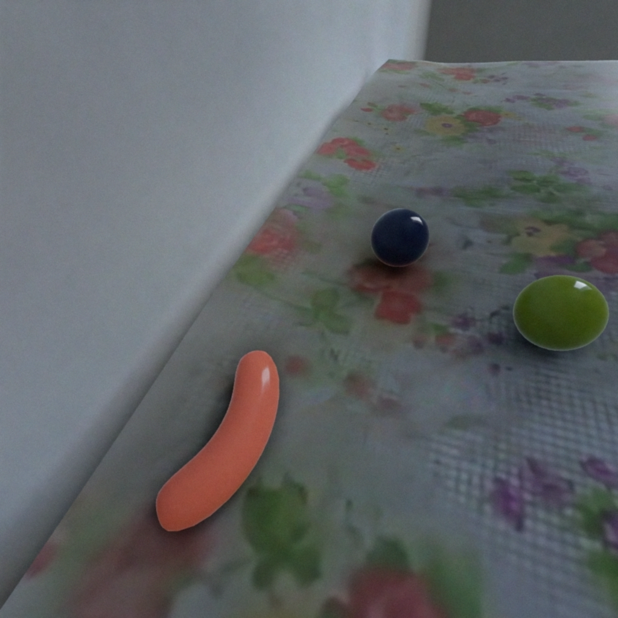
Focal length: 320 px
Give the depth of the green ball located at (584, 310) relative to the camera.
approx. 124 mm
what's the real distance the dark blue ball located at (403, 228) to the point at (93, 363)
approx. 161 mm
Tell me the distance from the viewpoint to the point at (203, 113).
approx. 177 mm
